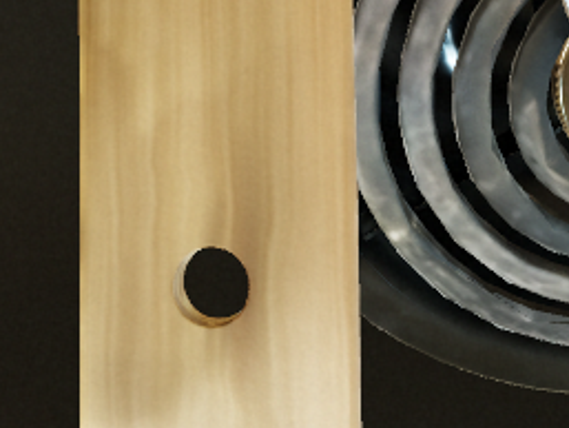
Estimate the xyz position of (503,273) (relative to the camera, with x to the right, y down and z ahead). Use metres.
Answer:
(0.049, 0.013, 0.312)

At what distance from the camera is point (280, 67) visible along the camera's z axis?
0.117m

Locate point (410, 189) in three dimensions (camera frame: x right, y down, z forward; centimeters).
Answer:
(2.9, -0.6, 31.5)

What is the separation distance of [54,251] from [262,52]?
0.213 metres

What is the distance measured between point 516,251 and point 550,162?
24 millimetres

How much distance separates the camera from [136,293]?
0.118m

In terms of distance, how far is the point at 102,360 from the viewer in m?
0.119

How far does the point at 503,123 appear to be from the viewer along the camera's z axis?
34.6cm

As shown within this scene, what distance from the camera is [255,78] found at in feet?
0.384

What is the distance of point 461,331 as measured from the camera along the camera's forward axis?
1.088 feet

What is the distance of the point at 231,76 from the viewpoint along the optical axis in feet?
0.384

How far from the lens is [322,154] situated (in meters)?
0.117

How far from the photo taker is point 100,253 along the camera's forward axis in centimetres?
11.8

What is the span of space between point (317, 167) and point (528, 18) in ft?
0.748

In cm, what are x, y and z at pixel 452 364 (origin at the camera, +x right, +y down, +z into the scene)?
(4.1, 3.7, 34.0)
